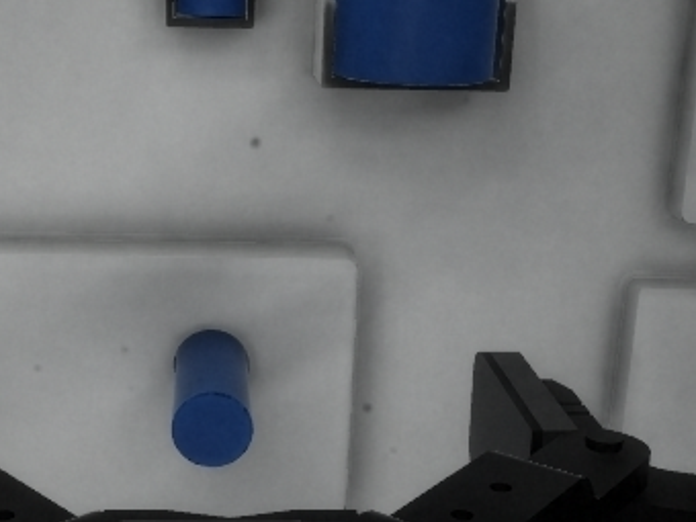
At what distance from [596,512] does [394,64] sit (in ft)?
0.368

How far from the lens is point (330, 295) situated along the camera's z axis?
268mm

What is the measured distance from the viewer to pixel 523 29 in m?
0.271

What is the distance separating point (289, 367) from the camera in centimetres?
27.1

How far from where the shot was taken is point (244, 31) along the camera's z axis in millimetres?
263

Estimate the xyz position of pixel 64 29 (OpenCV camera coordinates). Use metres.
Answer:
(-0.062, -0.051, 0.259)

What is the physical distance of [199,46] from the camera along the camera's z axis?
26.3 centimetres

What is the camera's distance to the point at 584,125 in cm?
27.8

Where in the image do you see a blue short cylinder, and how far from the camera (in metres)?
(211, 383), 0.237 metres

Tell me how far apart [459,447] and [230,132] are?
0.095 m

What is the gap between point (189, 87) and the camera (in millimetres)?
265

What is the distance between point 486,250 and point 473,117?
0.102 ft

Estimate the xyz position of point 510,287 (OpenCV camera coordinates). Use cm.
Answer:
(3.7, 0.6, 28.7)

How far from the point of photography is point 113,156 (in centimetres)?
26.8

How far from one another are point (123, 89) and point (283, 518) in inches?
5.63
